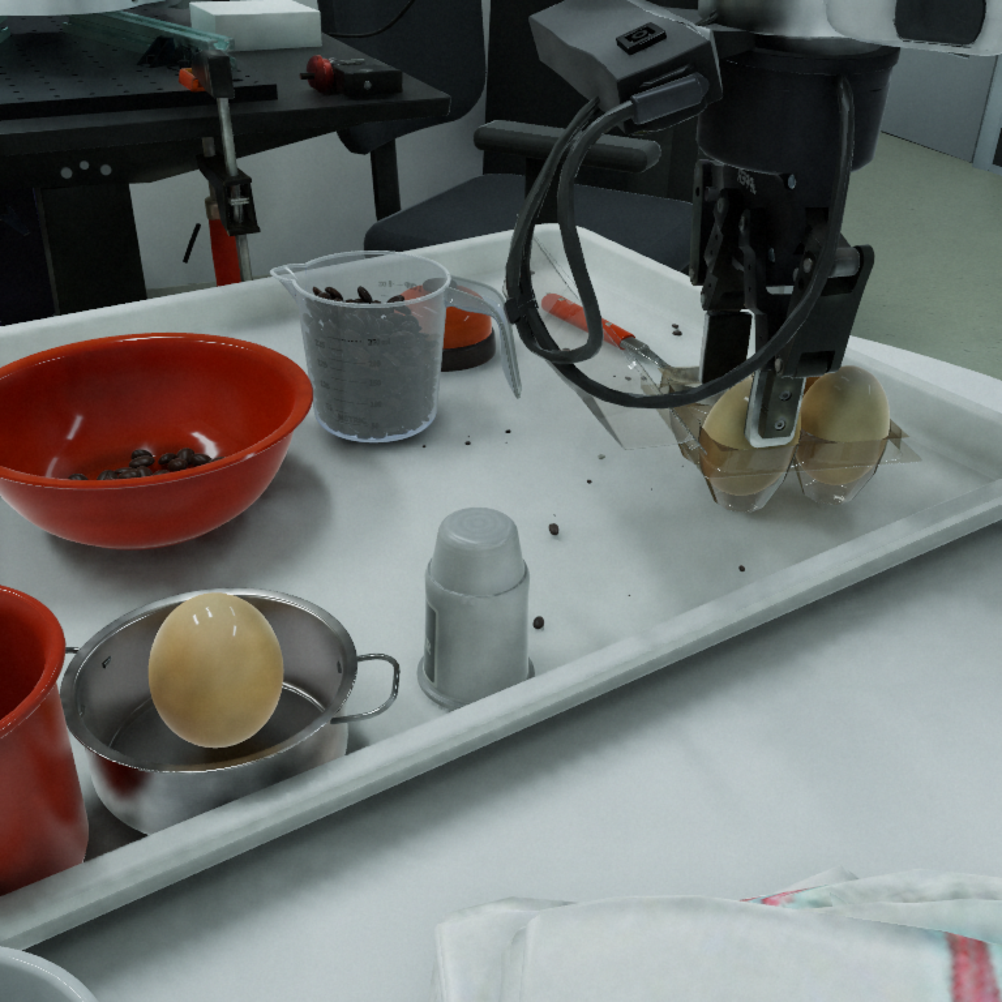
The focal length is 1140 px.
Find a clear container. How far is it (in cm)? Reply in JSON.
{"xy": [367, 355], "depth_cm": 58.0}
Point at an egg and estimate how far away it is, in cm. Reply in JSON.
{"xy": [202, 667], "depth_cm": 36.8}
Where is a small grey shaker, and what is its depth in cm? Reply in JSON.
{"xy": [461, 652], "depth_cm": 42.2}
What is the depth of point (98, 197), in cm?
93.1
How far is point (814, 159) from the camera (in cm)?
45.3
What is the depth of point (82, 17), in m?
1.05
